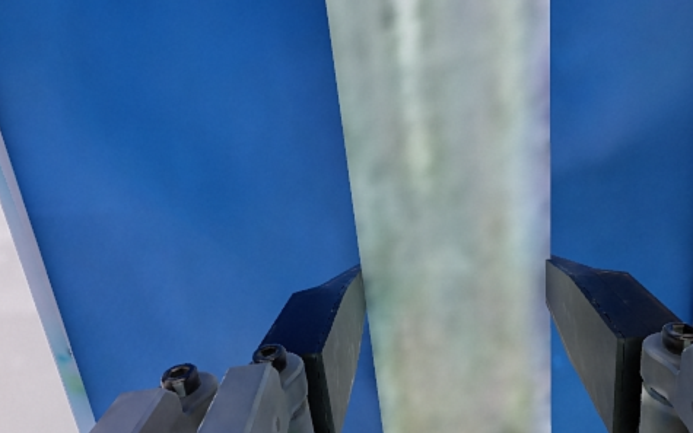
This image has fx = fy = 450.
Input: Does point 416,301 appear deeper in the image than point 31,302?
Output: No
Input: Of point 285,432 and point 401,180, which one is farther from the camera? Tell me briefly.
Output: point 401,180
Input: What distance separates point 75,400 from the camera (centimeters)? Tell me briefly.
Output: Depth: 22.6 cm.
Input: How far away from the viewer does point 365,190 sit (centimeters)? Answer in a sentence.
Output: The camera is 11.7 cm from point 365,190.
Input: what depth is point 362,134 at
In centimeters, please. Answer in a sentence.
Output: The camera is 11.3 cm from point 362,134.
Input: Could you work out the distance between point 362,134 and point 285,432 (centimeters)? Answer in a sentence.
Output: I'd say 7.1 cm.
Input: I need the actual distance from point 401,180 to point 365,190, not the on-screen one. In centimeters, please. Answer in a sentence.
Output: I get 1.0 cm.
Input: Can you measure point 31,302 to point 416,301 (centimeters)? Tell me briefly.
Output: Close to 17.6 cm.
